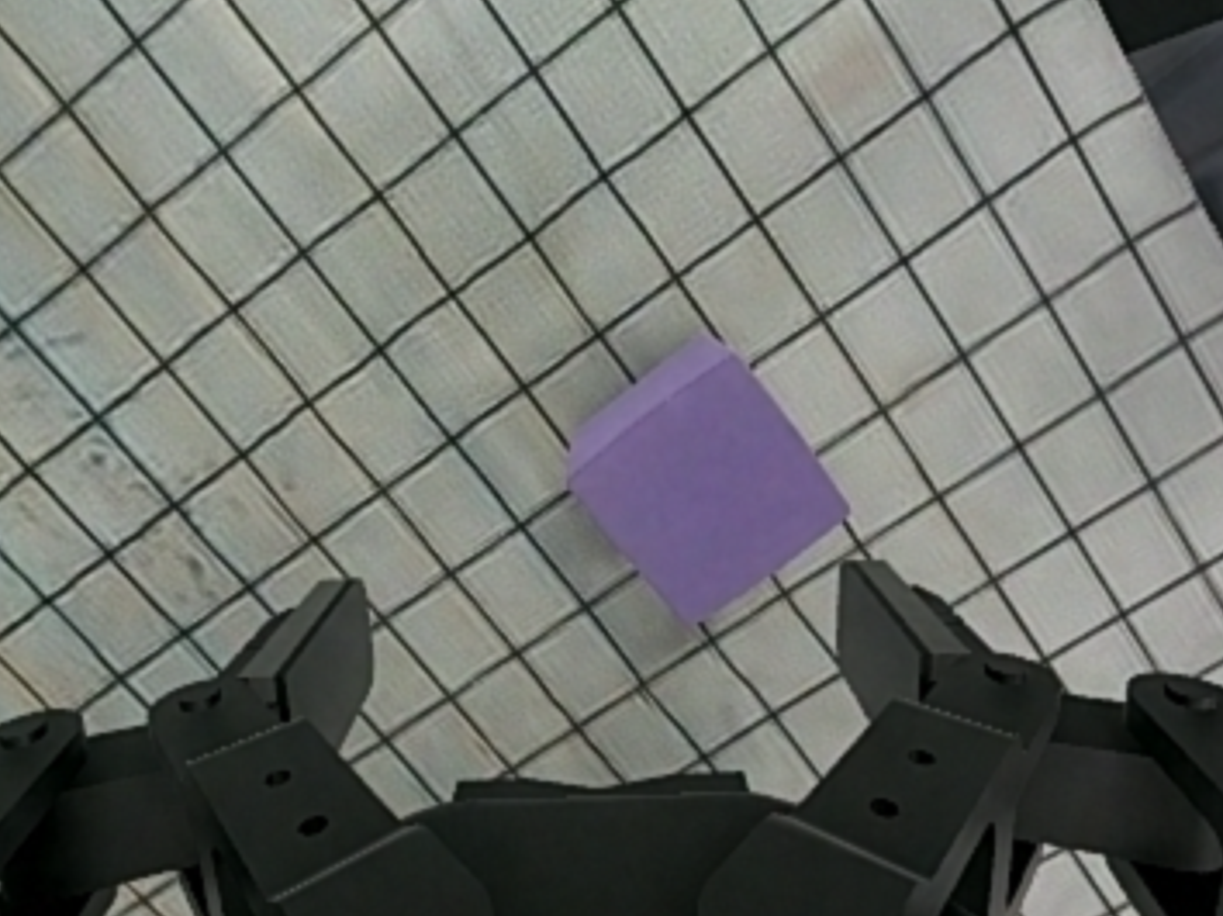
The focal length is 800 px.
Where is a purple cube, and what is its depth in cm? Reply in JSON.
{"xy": [699, 464], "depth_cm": 26.2}
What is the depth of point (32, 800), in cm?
8.6
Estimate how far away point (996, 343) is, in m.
0.320
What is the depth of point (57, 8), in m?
0.292
